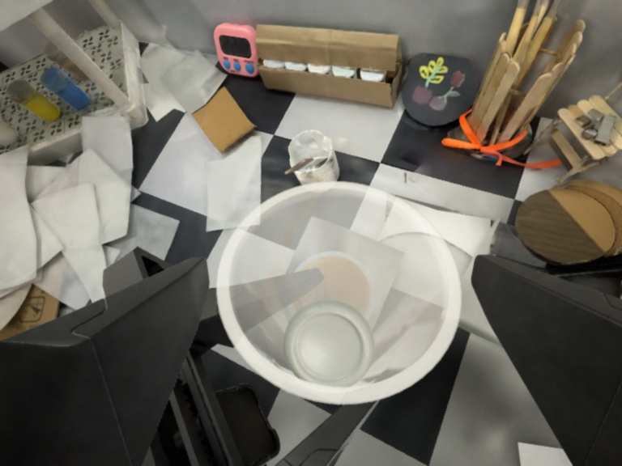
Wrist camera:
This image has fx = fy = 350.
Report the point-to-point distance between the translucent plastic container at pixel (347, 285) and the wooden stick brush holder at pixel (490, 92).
About 9.9 in.
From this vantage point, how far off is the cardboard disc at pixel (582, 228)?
About 12.2 in.
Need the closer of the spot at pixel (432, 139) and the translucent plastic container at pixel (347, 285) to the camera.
The translucent plastic container at pixel (347, 285).
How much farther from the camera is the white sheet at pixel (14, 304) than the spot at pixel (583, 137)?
About 4.4 in.
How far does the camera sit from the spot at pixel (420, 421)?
About 11.8 in.
